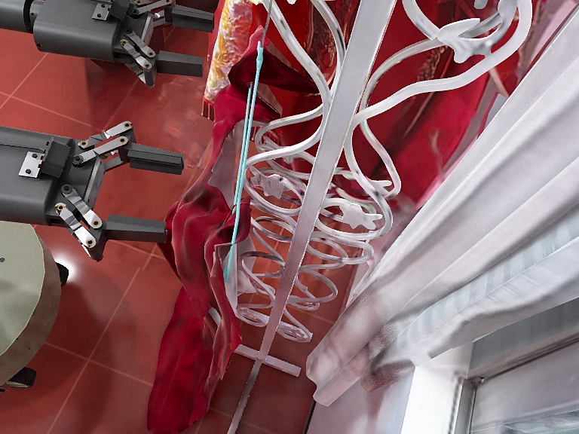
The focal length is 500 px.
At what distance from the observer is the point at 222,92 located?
68.6 centimetres

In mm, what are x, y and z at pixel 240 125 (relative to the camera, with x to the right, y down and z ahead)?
(-69, -129, 700)

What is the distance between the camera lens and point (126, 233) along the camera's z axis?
1.545 feet

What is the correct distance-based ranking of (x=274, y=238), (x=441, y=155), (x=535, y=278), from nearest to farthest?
1. (x=535, y=278)
2. (x=441, y=155)
3. (x=274, y=238)

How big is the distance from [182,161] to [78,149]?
0.10 m

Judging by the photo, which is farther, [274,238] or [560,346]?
[274,238]

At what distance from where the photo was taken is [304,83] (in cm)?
70.5

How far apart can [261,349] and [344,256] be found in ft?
1.99

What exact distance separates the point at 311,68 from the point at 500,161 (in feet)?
0.67

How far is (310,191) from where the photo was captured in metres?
0.67

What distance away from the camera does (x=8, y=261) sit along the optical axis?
134.3cm

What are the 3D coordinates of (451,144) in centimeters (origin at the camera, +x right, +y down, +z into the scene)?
(24.3, -10.9, 74.9)

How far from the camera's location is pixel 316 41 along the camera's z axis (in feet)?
2.56

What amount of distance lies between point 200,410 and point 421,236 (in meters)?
1.16

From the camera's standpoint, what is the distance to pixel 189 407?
60.59 inches

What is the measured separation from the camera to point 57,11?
61.0 centimetres

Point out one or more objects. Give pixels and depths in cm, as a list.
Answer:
- white metal clothes rack (359,51): 44.7 cm
- light blue wire (226,275): 47.7 cm

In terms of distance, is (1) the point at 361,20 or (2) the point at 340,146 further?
(2) the point at 340,146
